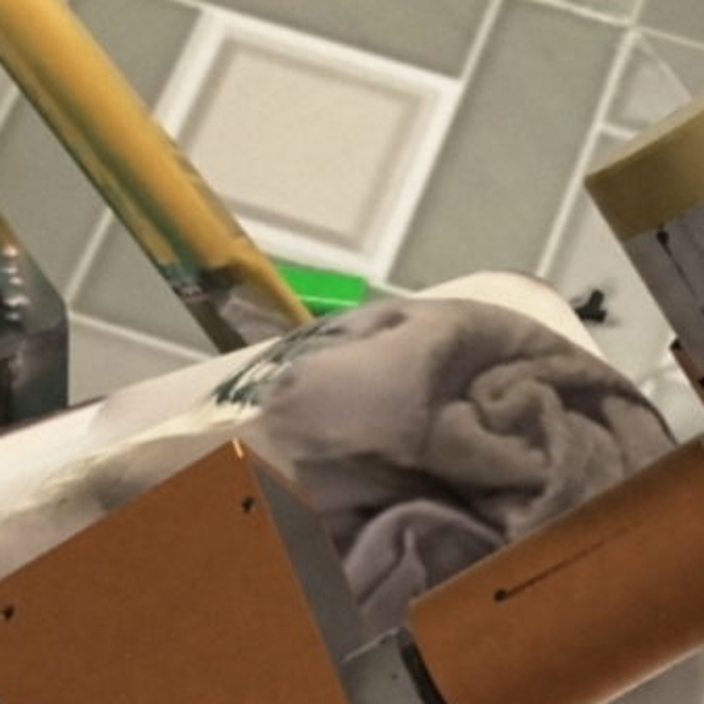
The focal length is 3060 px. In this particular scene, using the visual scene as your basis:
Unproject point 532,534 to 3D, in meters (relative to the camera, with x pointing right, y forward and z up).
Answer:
(0.042, 0.712, -0.042)

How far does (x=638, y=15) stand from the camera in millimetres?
2129

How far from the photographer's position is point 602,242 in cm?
200.4

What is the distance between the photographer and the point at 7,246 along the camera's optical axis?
5.163 ft

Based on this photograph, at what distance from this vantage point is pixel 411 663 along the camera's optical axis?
2.414 ft

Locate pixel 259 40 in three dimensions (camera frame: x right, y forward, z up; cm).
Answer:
(-6.3, 208.7, 21.1)

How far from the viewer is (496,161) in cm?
203.9

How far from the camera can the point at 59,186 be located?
1.997 meters

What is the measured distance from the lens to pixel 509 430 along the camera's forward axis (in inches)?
34.70

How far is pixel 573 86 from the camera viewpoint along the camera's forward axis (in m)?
2.085

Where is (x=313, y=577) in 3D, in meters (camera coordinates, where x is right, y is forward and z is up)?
(-0.009, 0.742, -0.055)

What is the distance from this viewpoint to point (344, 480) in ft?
2.877
